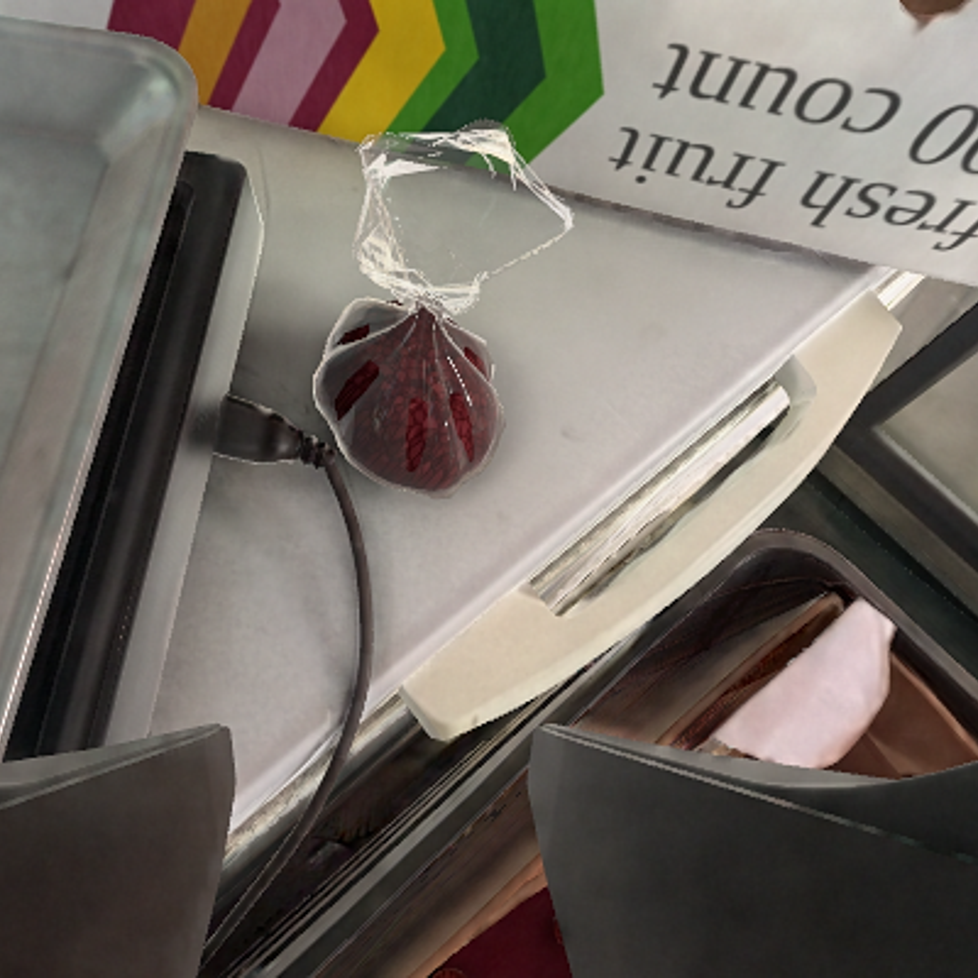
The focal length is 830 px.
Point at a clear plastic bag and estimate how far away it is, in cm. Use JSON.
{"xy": [433, 394], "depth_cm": 28.2}
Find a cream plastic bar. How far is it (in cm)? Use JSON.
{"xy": [446, 700], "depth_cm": 31.1}
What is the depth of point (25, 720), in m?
0.204
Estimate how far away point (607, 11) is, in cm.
30.3
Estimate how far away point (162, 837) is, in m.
0.080
